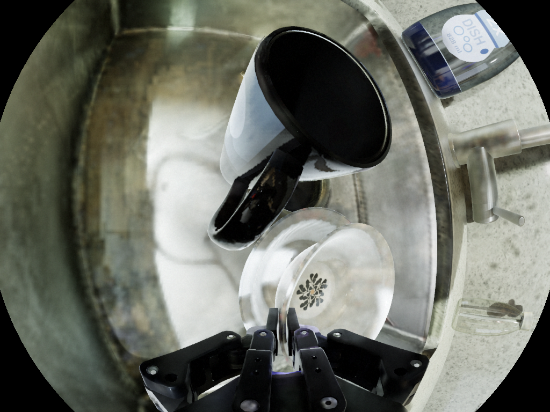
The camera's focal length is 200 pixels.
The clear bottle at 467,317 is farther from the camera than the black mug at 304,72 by 0.044 metres.
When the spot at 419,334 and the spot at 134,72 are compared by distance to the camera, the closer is the spot at 134,72.
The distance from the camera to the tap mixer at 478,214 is 0.175 metres.
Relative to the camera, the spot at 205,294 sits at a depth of 0.193 metres.
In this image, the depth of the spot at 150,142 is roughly 0.179 metres.
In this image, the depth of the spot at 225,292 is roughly 0.203 metres.
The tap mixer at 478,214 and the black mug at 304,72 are 0.296 metres apart.
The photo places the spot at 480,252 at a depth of 0.197 metres.
